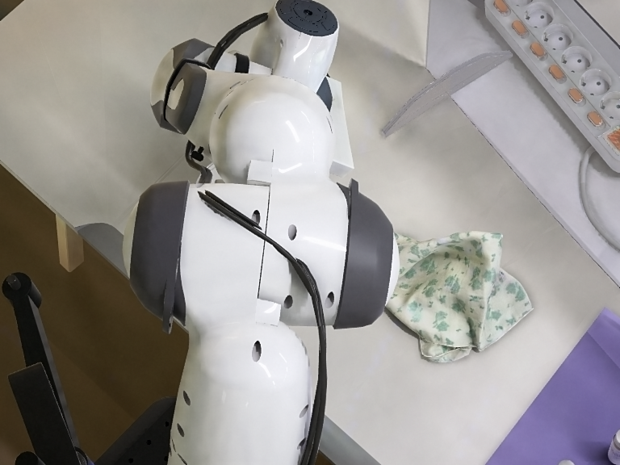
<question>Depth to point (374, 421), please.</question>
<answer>Maybe 1.74 metres.</answer>
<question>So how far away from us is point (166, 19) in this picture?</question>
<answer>It's roughly 2.00 metres from the lens.</answer>
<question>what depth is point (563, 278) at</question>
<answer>It's about 1.80 metres away.</answer>
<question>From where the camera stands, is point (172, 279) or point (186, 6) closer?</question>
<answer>Point (172, 279) sits closer.</answer>
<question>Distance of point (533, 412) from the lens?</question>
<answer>It's roughly 1.73 metres from the lens.</answer>
